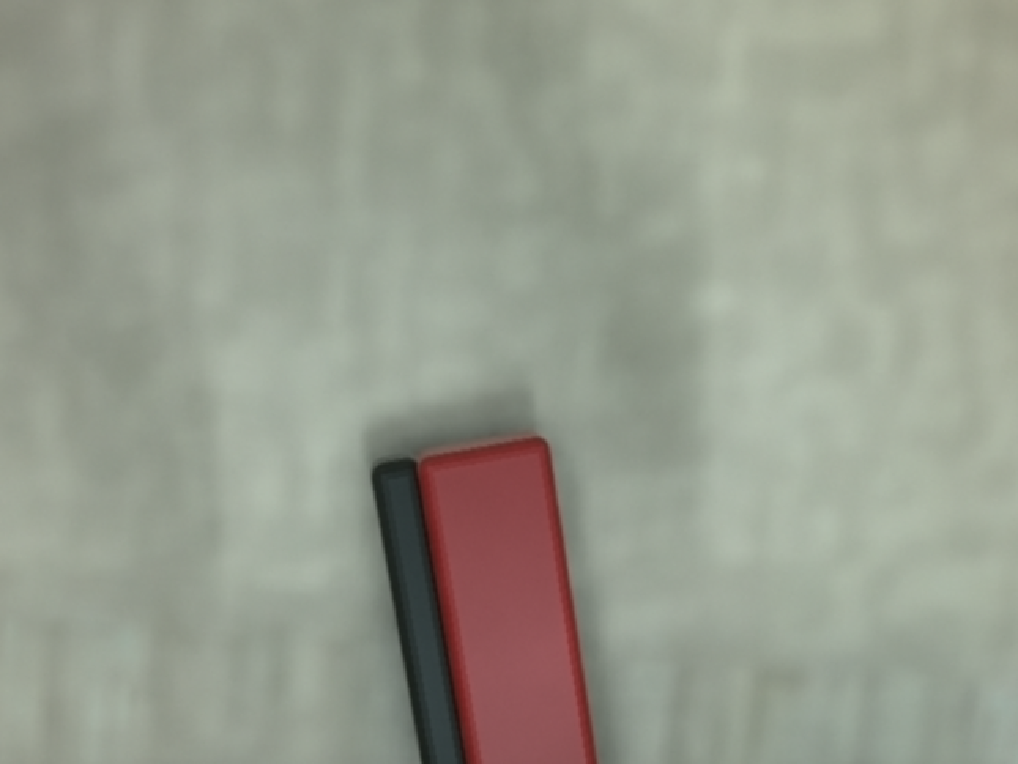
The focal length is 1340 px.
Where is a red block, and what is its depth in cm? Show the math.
Pixel: (457, 517)
Endpoints: (400, 648), (576, 617)
Size in the image = sqrt((576 - 400)**2 + (648 - 617)**2) = 179 px
Actual size ~ 1.5 cm
Distance = focal length * actual size / size in the image = 1340 * 1.5 / 179 = 11.2 cm
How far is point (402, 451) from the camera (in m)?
0.12
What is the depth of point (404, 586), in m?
0.11
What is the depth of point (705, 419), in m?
0.12
